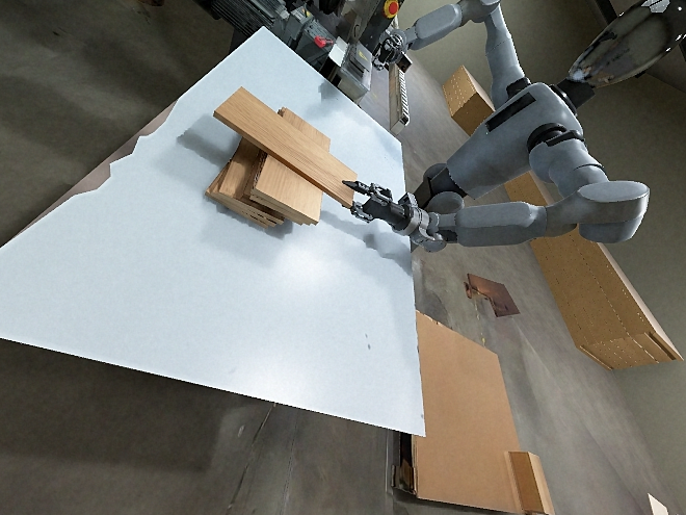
**Order the tan board at (331, 177) and the surface at (450, 233) by distance to the camera: which is closest?**
tan board at (331, 177)

**Depth of the surface at (602, 56) from the viewer? In cm, please. Digits only.**
78.9

**From the camera, how far is the surface at (391, 43)? In cm, please. Digits only.**
84.8

**please estimate depth for the surface at (419, 466)
In cm, please. Digits only.**
126.6

**From where this photo was taken, how far away is the surface at (439, 13)? In cm, please. Digits only.**
100.0

**the surface at (445, 478) further than 90 cm from cam
Yes or no?**
yes

**Please report the distance between the lens and the surface at (586, 192). In cm, please. Digits only.**
55.3

**Find the real distance, not the image one, between the tan board at (331, 177) and the surface at (419, 466). In cm, please. Digits only.**
147.0

